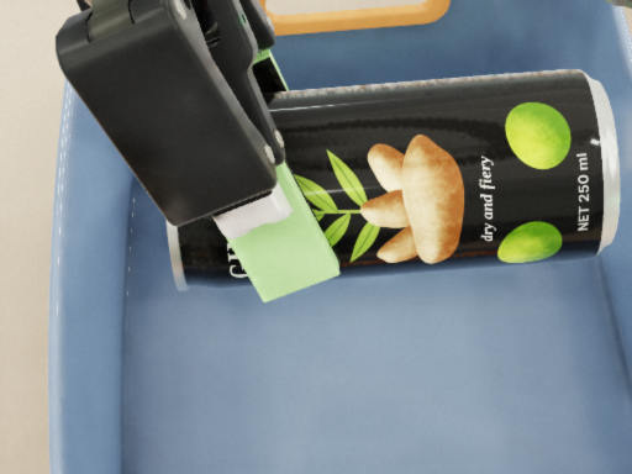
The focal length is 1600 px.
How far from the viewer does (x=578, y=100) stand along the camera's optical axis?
1.366 feet

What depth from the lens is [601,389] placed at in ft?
1.91

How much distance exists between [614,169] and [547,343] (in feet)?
0.62

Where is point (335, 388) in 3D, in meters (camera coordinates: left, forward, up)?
(-0.007, 0.585, -0.055)

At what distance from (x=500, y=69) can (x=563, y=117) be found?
0.845 feet

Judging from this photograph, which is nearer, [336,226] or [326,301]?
[336,226]

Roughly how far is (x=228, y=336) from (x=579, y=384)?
0.431 ft

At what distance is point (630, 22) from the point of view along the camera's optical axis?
71.5cm

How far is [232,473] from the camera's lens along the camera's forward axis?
0.56 meters

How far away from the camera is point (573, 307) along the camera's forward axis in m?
0.61

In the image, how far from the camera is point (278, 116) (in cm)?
41.8

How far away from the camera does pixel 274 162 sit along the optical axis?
388mm

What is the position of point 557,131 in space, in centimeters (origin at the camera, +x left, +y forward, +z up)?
(-6.2, 41.2, 2.7)

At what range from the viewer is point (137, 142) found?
35.2 cm

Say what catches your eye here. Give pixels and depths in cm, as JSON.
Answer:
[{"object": "black can", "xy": [526, 206], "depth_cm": 41.3}]

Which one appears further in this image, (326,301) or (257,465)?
(326,301)

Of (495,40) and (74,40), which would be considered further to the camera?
(495,40)

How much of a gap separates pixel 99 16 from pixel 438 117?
11.0 cm
